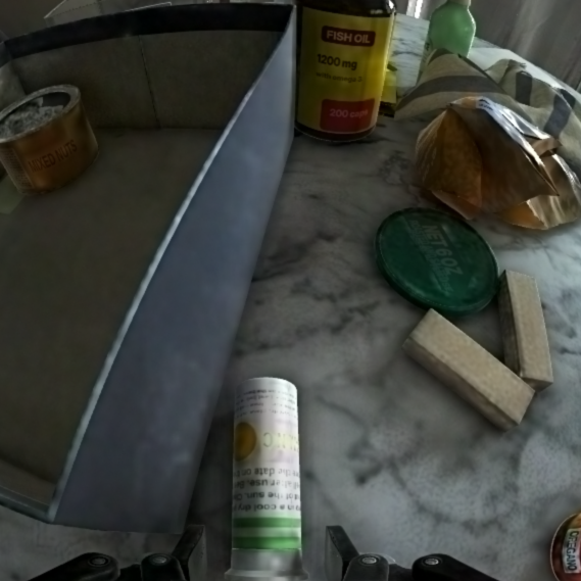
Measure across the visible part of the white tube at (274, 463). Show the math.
True size ≈ 2.8 cm
Edges: (233, 463), (298, 463)
Apparent size = 298 - 233 = 65 px
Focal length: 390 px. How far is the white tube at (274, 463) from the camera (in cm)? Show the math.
Distance from the camera = focal length * true size / apparent size = 390 * 2.8 / 65 = 16.8 cm
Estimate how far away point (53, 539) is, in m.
0.159
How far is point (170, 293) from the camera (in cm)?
9.9
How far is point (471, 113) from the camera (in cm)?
20.4
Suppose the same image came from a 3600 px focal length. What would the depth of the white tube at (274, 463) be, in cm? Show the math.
Distance from the camera = focal length * true size / apparent size = 3600 * 2.8 / 65 = 155.1 cm
